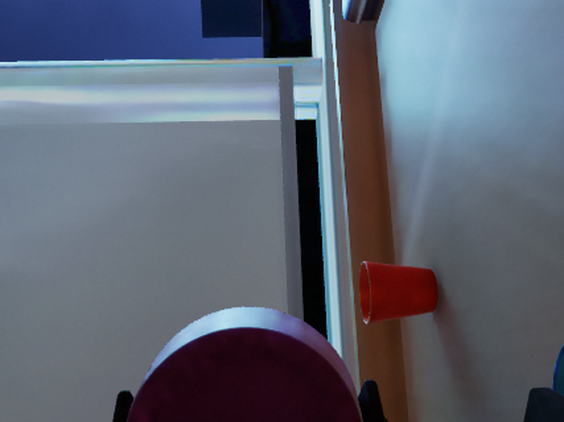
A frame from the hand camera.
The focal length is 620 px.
Input: Find the depth of point 134,420. Measure in centimetres. Tell me briefly.
Output: Close to 13.3 centimeters.
Input: Find the depth of point 371,265. Measure in centimetres. Tell me briefly.
Output: Close to 74.9 centimeters.
Input: Find the depth of the orange-red plastic cup located at 419,288. Measure in centimetres. Tell me briefly.
Output: Close to 73.8 centimeters.
Input: Find the depth of point 181,404. Measure in centimetres. Tell me briefly.
Output: Close to 13.4 centimeters.
Input: Find the depth of point 385,379. Measure in centimetres. Tell me briefly.
Output: Close to 92.9 centimeters.
Input: Find the depth of point 353,102. Measure in centimetres. Tell me briefly.
Output: Close to 105.7 centimeters.
Input: From this vantage point, how far off is point 379,128? Measure in centimetres. Tell me briefly.
Output: 104.5 centimeters from the camera.
